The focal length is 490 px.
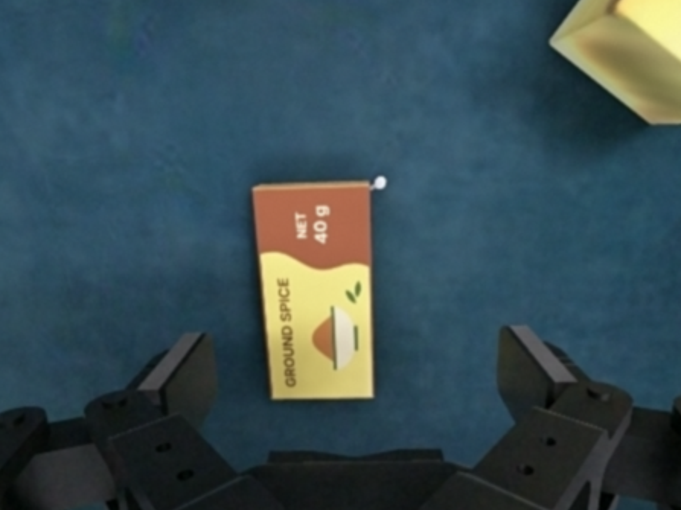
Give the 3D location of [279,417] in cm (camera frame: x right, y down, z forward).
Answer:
(-3.8, 10.2, 30.5)

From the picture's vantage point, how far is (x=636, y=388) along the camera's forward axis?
289mm

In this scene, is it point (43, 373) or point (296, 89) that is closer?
point (296, 89)

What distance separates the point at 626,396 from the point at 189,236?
23.5 cm

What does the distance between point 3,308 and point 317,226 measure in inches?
7.85

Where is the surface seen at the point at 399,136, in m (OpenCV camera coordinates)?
(0.031, -0.062, 0.262)

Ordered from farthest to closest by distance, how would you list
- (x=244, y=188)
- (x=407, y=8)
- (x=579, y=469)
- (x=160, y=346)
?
(x=160, y=346)
(x=244, y=188)
(x=407, y=8)
(x=579, y=469)

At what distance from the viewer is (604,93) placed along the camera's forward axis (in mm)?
253

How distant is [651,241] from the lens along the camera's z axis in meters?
0.269

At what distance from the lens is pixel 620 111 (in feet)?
0.834

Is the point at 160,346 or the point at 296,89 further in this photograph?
the point at 160,346

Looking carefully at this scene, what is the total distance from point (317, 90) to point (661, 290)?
0.219 m

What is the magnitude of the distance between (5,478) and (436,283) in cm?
22.7

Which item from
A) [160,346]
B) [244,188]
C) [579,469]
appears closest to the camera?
[579,469]

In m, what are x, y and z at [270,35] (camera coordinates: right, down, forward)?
(-0.035, -0.109, 0.254)

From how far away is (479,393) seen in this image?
11.59 inches

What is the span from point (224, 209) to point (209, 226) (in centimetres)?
1.3

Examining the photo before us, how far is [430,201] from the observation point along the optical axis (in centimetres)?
26.9

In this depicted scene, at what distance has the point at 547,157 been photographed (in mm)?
261

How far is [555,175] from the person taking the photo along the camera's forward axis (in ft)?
0.863

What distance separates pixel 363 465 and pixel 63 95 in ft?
0.870

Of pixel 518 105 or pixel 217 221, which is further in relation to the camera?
pixel 217 221

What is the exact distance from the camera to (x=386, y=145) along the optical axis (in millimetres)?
264
